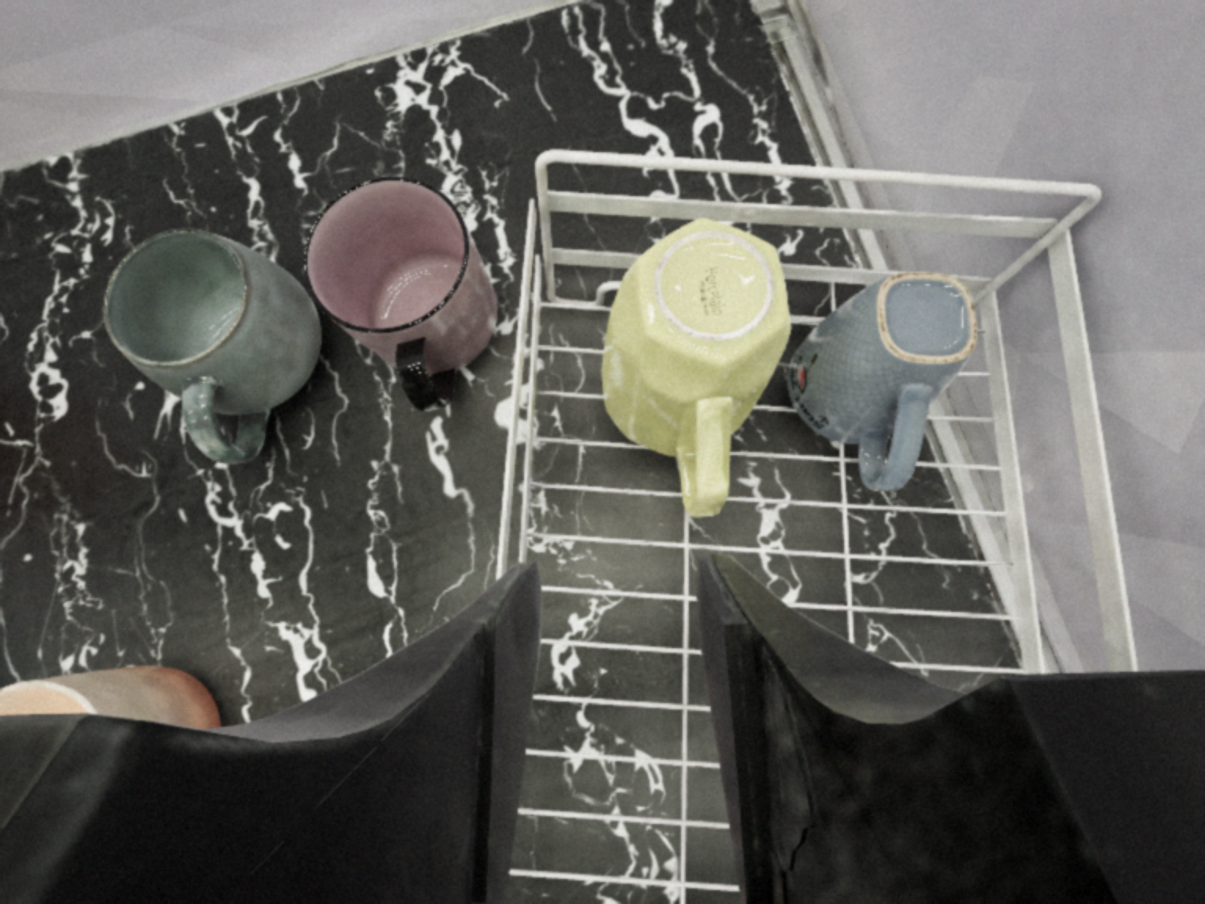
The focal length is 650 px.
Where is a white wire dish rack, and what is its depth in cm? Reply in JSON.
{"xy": [1106, 564], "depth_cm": 28.0}
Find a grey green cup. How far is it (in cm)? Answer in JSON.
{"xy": [187, 300], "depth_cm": 40.7}
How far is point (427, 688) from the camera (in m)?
0.082
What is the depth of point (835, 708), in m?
0.065
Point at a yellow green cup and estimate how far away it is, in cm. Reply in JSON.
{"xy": [717, 330], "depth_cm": 24.8}
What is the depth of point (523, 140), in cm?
45.0
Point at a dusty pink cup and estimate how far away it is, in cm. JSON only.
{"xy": [429, 281], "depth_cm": 42.4}
